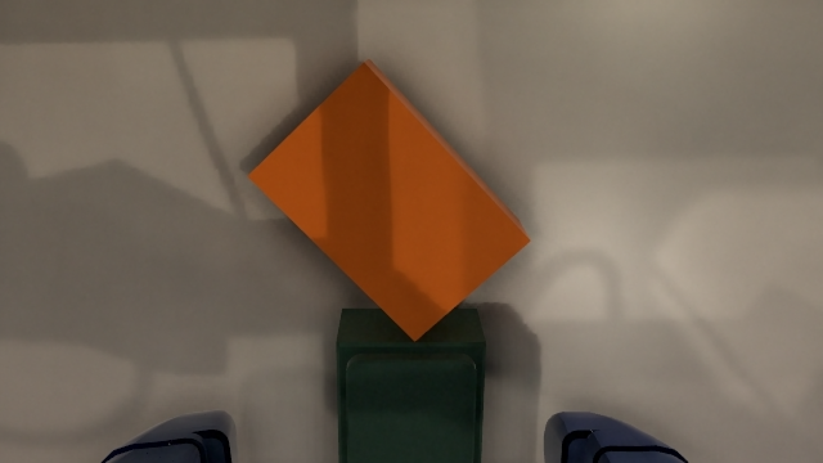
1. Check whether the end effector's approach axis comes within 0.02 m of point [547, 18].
No.
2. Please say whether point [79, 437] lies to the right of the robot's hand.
No.
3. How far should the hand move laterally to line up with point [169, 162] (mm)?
left 27
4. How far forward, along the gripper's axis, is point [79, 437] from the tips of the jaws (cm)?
1.2
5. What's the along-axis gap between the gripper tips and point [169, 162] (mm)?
12
